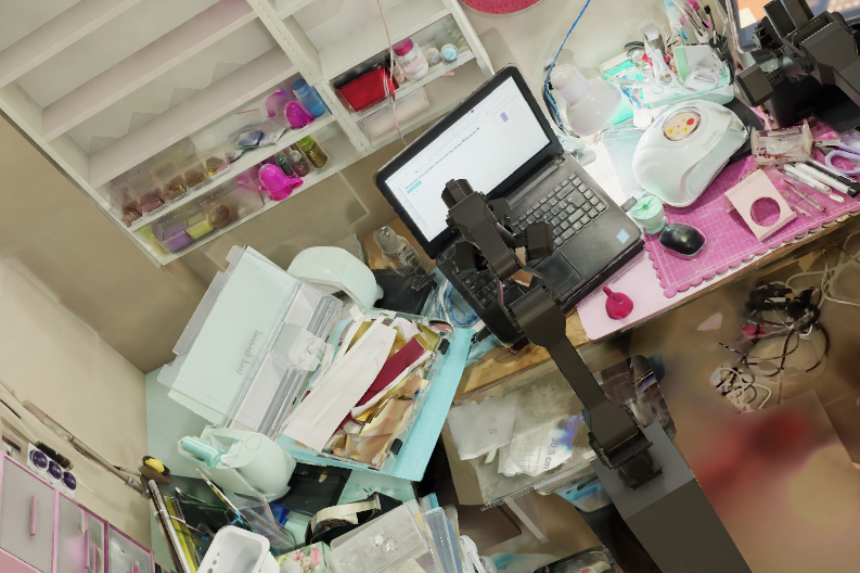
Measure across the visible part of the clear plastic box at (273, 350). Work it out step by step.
True size: about 51.2 cm
Endpoints: (189, 321), (423, 404)
Apparent size = sqrt((423 - 189)^2 + (404 - 321)^2) = 248 px
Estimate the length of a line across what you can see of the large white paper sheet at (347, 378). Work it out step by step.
True size: about 29.4 cm
Endpoints: (300, 442), (387, 326)
Apparent size = sqrt((387 - 300)^2 + (442 - 326)^2) = 145 px
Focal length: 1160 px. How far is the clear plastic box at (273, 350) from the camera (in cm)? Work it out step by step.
Distance = focal length * true size / apparent size = 1160 * 51.2 / 248 = 239.5 cm
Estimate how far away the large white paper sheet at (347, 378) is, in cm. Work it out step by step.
Distance = focal length * true size / apparent size = 1160 * 29.4 / 145 = 235.2 cm
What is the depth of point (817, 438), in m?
2.70
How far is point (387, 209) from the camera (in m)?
2.65
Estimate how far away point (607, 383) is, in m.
2.33
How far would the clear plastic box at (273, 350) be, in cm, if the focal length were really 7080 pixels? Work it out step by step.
Distance = focal length * true size / apparent size = 7080 * 51.2 / 248 = 1461.7 cm
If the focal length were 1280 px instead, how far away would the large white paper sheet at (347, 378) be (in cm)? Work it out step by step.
Distance = focal length * true size / apparent size = 1280 * 29.4 / 145 = 259.5 cm
